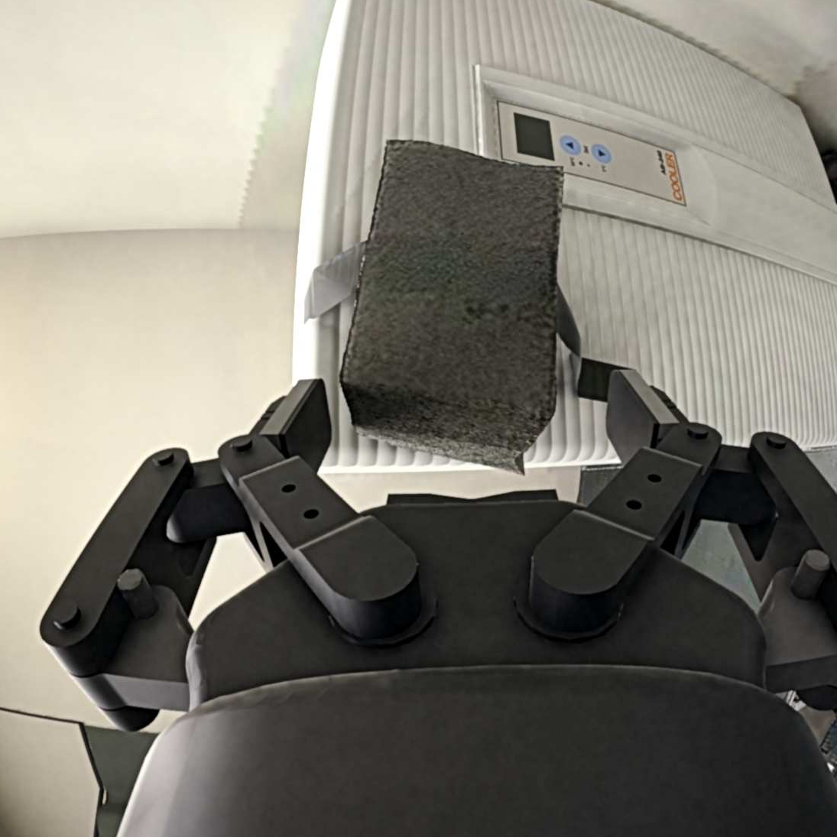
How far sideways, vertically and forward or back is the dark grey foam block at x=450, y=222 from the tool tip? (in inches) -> Approximately 0.2 inches to the left, 2.0 inches up and 0.7 inches forward.
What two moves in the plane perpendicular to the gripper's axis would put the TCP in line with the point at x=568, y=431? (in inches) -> To line the gripper up with the point at x=568, y=431 in its own frame, it should move 1.8 inches to the right and 1.8 inches down.
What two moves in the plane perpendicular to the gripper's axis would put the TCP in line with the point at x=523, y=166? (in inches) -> 0.8 inches to the right and 2.7 inches up, roughly.
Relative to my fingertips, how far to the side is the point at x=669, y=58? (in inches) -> Close to 6.2 inches to the right.
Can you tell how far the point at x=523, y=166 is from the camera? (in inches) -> I'd say 6.1 inches.
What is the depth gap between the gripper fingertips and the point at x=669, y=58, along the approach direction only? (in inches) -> 9.5 inches.
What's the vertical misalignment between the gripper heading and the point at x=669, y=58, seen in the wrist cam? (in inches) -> Offset is 6.9 inches up.
